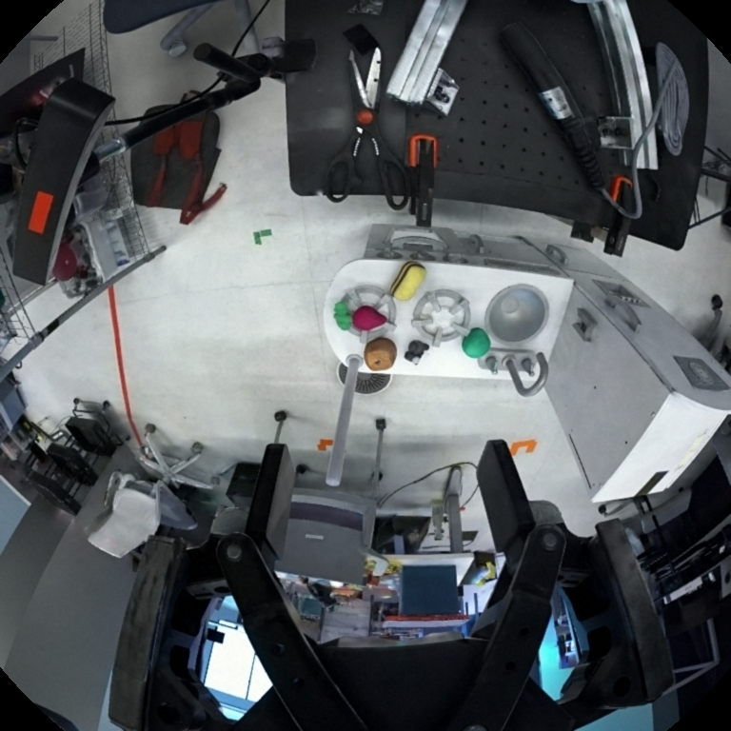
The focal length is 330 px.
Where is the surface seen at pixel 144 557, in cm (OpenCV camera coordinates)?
(-5.9, 5.1, 6.3)

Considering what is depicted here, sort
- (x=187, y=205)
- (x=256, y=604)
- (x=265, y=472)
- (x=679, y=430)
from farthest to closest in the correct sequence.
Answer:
(x=187, y=205) > (x=679, y=430) > (x=265, y=472) > (x=256, y=604)

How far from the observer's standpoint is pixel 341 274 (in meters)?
0.686

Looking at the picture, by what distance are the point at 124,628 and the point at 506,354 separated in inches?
32.35

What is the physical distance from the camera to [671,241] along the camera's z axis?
1.041ft

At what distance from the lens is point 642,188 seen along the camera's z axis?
0.286 m

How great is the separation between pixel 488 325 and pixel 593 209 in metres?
0.415

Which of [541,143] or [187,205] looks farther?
[187,205]

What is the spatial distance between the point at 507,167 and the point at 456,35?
17.0 cm

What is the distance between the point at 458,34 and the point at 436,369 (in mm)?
714

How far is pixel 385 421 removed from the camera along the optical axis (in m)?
1.559

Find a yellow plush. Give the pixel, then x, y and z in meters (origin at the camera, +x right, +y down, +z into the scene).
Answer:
(412, 272), at (0.093, -0.182, 0.620)

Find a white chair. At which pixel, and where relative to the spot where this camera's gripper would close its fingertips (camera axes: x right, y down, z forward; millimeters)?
(156, 510), offset (-1199, 799, 1347)

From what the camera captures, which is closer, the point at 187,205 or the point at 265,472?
the point at 265,472

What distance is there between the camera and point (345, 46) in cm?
23.9

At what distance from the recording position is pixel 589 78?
21.2cm

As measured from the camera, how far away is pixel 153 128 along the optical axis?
185 millimetres

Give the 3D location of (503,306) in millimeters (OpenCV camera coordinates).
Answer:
(343, -146, 758)

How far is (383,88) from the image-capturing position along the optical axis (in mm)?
272
